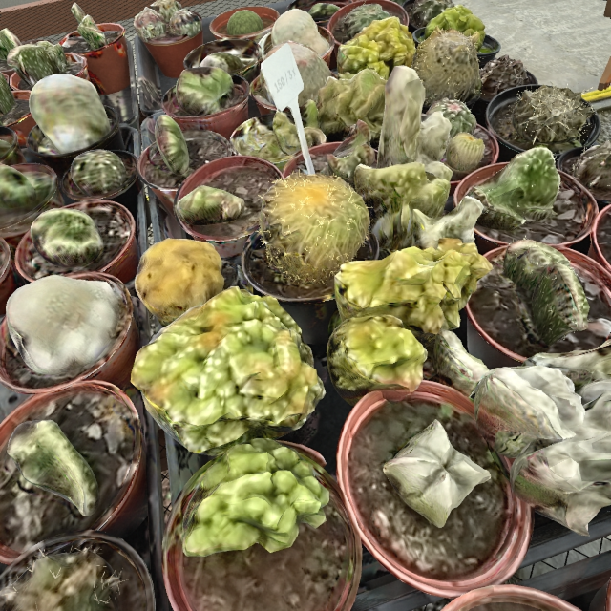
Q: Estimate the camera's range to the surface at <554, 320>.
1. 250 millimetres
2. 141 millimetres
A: 1. 250 millimetres
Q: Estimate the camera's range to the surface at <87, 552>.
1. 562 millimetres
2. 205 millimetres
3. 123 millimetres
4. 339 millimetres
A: 2. 205 millimetres
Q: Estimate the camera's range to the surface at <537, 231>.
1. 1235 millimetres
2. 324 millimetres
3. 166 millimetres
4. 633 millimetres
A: 2. 324 millimetres
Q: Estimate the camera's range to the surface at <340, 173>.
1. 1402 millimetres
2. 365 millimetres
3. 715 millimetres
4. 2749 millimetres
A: 2. 365 millimetres
